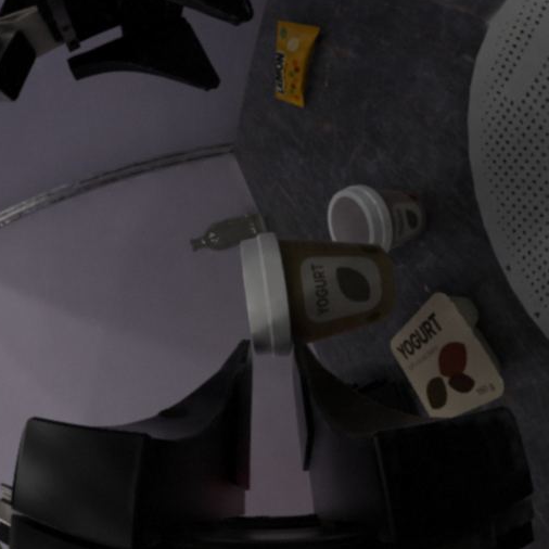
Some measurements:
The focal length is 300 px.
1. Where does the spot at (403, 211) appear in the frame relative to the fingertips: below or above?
above
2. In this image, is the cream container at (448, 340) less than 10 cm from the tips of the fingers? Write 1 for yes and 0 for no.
0
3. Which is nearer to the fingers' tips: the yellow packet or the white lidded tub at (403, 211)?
the white lidded tub
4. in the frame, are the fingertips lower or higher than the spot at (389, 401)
higher
